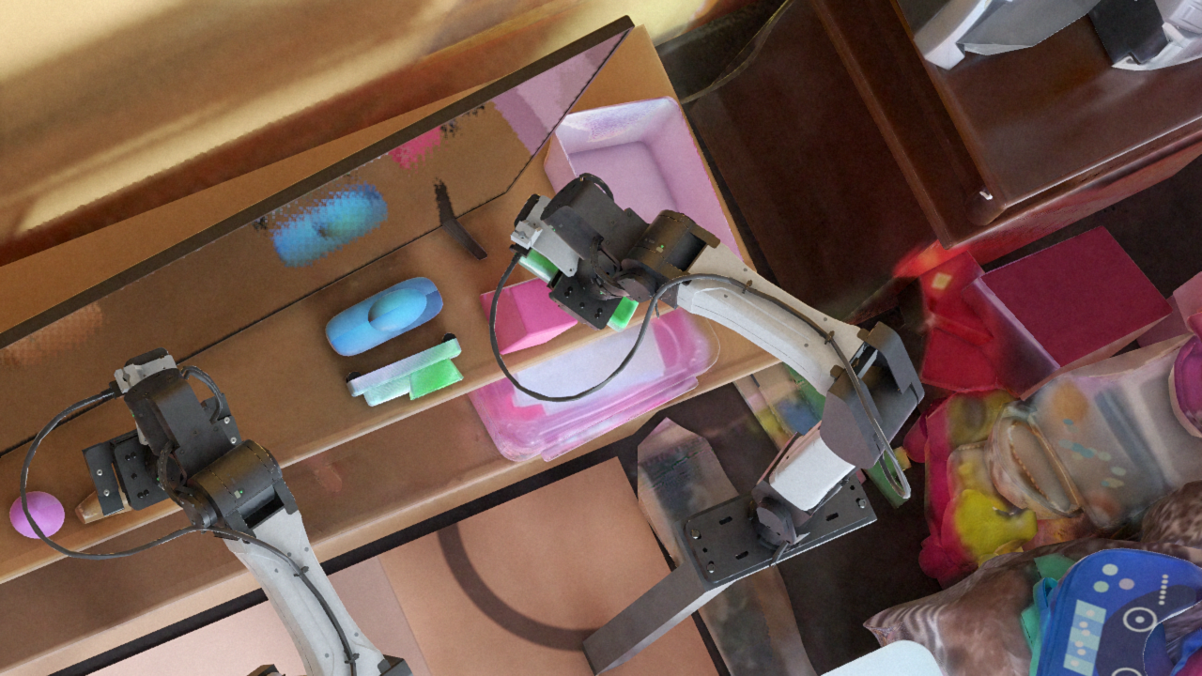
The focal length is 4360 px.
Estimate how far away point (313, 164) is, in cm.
455.7
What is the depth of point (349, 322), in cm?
448.5
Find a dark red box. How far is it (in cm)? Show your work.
Pixel: (1024, 298)
Edge pixels: (980, 347), (1140, 269)
Apparent size = sqrt((1140 - 980)**2 + (347 - 269)**2) = 178 px
Real size ~ 21.4 cm
Depth = focal length * real size / apparent size = 4360 * 21.4 / 178 = 524.2 cm
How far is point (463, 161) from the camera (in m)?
4.282
